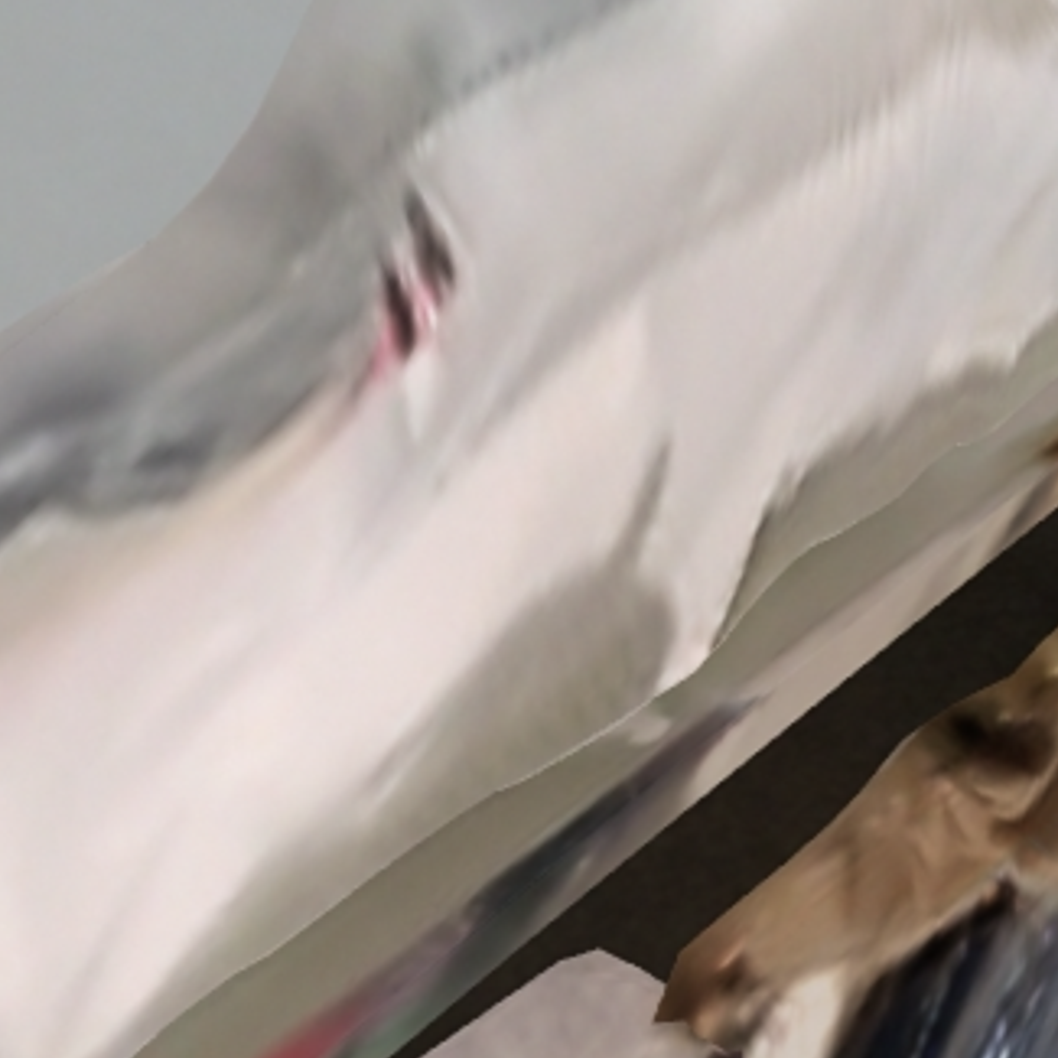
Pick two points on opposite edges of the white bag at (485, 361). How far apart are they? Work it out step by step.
True size: about 16.4 cm
Endpoints: (268, 88), (714, 650)
Size in the image = sqrt((714 - 268)^2 + (650 - 88)^2) = 717 px
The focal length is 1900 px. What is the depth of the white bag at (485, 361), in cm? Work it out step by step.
Depth = focal length * true size / size in the image = 1900 * 16.4 / 717 = 43.5 cm
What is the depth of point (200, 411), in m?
0.40
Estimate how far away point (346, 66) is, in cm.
40.5
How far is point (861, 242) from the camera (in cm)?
45.6
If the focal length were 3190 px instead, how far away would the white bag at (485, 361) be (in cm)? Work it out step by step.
Depth = focal length * true size / size in the image = 3190 * 16.4 / 717 = 73.0 cm
